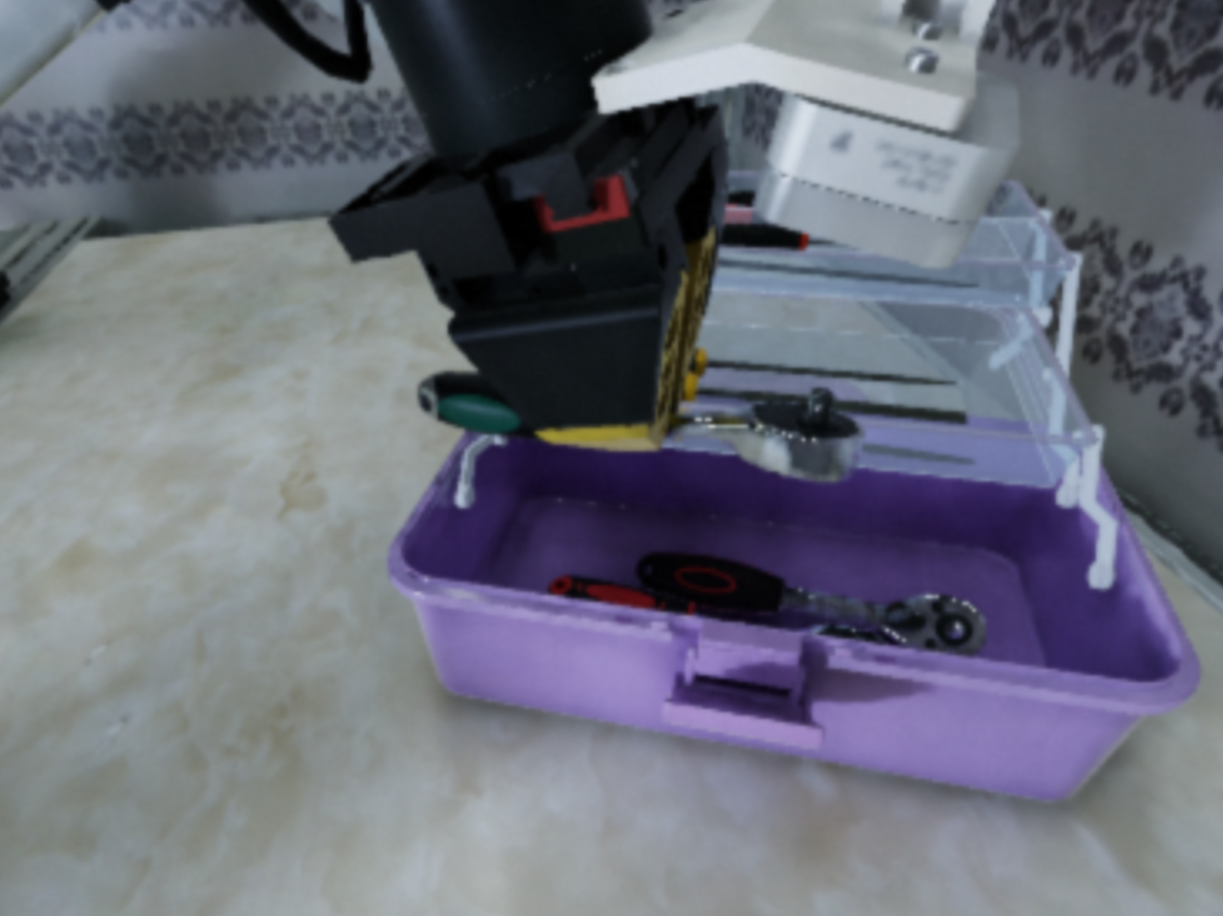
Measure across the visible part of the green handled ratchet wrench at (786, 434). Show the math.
Physical span ≈ 5.8 cm
Opposite edges: (664, 434), (864, 434)
Span in pixels = 864 - 664 = 200 px
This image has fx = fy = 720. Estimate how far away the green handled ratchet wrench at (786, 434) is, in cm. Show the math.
Depth = focal length · physical span / span in pixels = 720 · 5.8 / 200 = 20.9 cm
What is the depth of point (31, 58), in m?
0.468
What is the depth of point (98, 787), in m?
0.278
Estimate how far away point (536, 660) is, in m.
0.271
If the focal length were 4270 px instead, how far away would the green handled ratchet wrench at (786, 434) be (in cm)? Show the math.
Depth = focal length · physical span / span in pixels = 4270 · 5.8 / 200 = 123.8 cm
